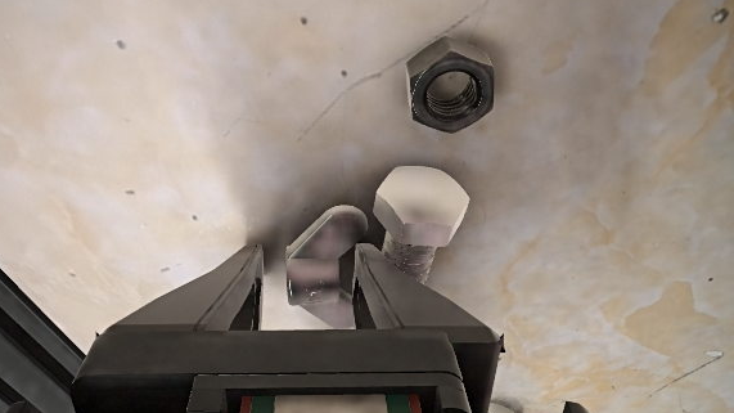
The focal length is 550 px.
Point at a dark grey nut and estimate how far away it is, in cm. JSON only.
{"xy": [450, 112], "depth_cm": 14.4}
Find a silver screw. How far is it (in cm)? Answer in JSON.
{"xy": [408, 197], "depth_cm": 15.3}
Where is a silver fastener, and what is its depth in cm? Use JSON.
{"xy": [309, 282], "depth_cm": 17.0}
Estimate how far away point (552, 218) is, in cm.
17.6
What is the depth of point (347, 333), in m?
0.107
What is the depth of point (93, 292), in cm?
19.9
